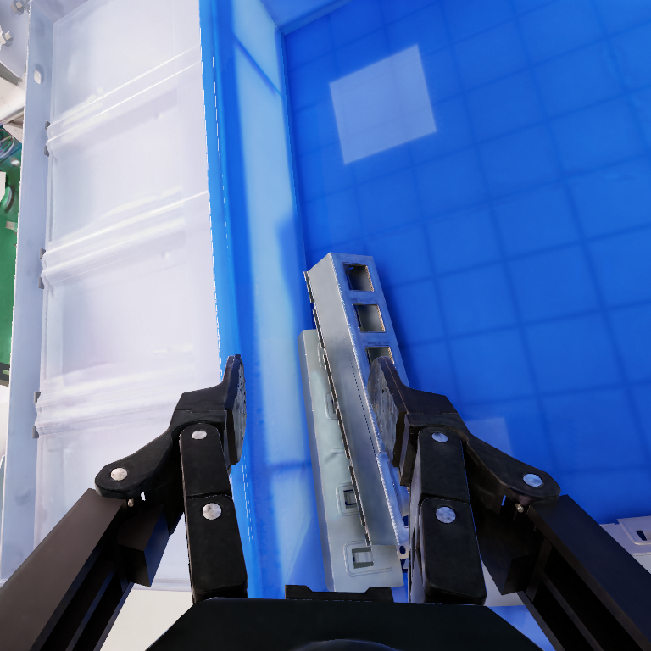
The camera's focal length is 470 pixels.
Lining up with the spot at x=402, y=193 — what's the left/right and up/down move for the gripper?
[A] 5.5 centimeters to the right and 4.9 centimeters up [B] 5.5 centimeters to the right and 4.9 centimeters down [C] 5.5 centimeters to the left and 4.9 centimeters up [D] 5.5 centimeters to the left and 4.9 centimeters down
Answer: [A]
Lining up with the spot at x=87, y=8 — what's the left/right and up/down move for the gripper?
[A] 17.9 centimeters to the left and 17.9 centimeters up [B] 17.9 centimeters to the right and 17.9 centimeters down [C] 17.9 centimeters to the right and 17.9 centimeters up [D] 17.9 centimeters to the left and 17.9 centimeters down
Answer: [A]
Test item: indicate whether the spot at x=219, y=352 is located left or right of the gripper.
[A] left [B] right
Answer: [A]
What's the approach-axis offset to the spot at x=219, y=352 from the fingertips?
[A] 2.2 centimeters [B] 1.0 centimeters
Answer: [A]
